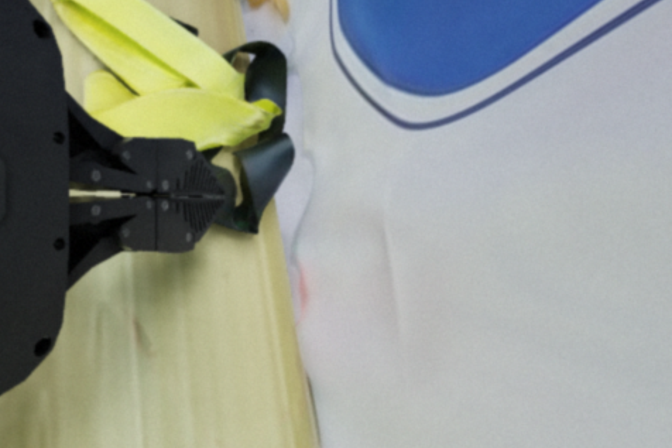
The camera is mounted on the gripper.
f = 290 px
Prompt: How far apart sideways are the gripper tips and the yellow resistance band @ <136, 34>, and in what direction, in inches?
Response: Approximately 2.7 in left.

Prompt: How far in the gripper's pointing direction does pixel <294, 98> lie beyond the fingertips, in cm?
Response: About 11.9 cm.

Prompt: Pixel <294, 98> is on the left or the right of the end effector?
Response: Easy: right.

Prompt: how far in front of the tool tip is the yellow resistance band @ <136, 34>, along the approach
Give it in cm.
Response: 3.3 cm or so.

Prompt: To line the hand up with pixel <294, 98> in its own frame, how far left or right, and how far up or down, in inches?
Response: Go 1.8 in right and 4.3 in up.

